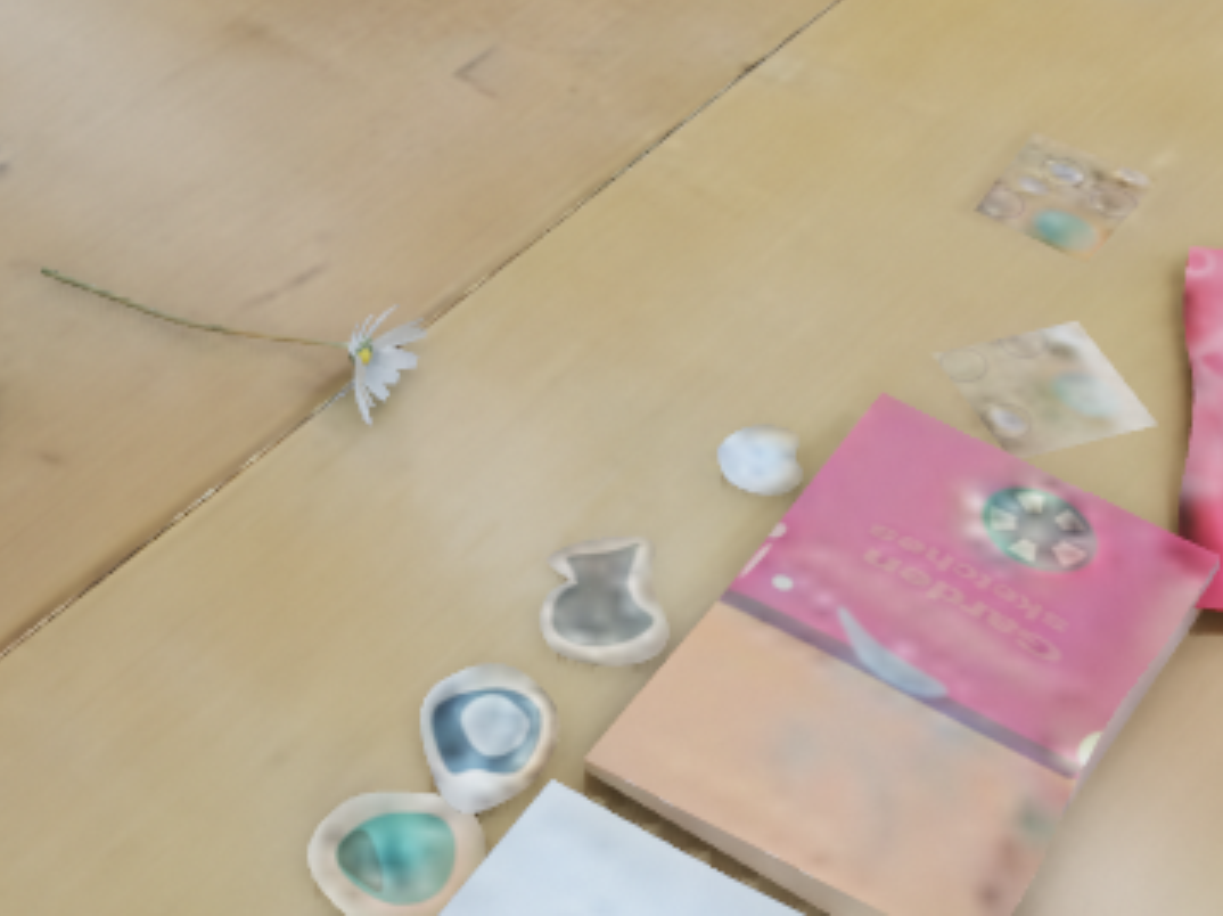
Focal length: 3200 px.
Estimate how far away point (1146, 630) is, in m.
1.236
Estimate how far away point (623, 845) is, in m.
1.152
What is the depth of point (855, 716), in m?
1.211
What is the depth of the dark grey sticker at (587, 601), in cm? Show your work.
Real size ≈ 4.6 cm
Edges: (544, 601), (659, 601)
Apparent size = 659 - 544 = 115 px
Depth = focal length * real size / apparent size = 3200 * 4.6 / 115 = 128.0 cm
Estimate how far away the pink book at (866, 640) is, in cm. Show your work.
Real size ≈ 15.6 cm
Edges: (744, 565), (1087, 778)
Apparent size = sqrt((1087 - 744)^2 + (778 - 565)^2) = 404 px
Depth = focal length * real size / apparent size = 3200 * 15.6 / 404 = 123.6 cm
